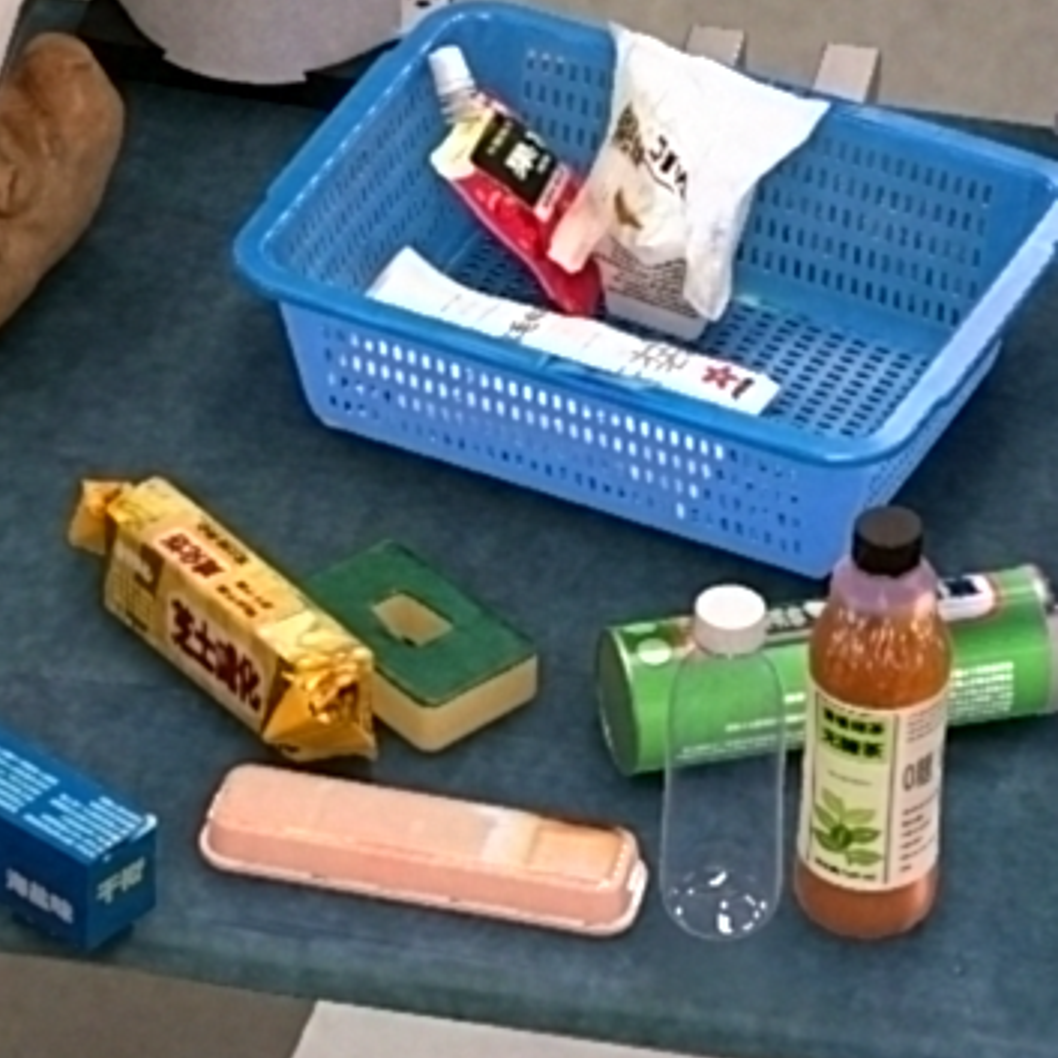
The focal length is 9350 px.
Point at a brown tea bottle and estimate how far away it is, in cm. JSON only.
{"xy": [885, 729], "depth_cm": 411.3}
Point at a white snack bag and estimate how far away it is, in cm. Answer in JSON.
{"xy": [663, 178], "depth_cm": 449.3}
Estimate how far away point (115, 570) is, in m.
4.36
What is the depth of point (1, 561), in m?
4.42
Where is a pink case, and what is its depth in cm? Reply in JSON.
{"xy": [531, 876], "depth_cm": 419.3}
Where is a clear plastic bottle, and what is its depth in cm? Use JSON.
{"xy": [708, 774], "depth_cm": 412.7}
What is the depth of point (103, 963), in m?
4.23
